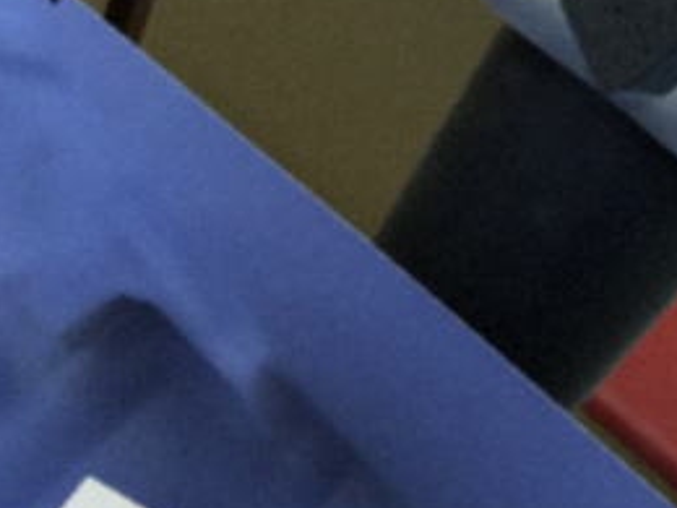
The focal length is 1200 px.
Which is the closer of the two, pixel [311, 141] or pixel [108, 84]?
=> pixel [108, 84]
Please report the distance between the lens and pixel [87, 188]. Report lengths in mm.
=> 435
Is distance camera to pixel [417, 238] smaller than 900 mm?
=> yes
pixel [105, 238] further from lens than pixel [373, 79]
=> no
